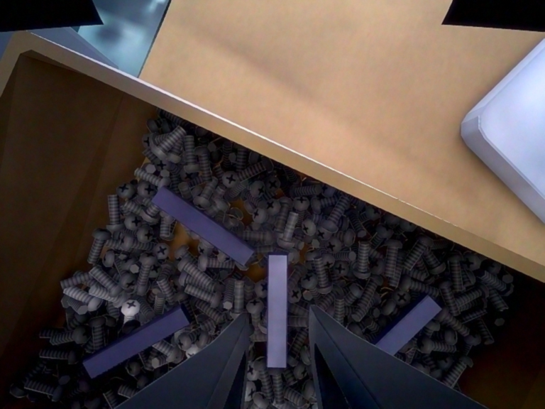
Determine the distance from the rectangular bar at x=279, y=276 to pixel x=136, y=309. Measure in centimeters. about 7.2 centimeters
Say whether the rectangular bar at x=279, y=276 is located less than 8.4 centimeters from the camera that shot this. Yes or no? no
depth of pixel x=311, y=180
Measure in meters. about 0.153 meters
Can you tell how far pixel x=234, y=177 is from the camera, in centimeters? about 13.5 centimeters
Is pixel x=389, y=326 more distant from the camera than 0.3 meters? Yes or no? no
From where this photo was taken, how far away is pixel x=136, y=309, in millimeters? about 137 millimeters
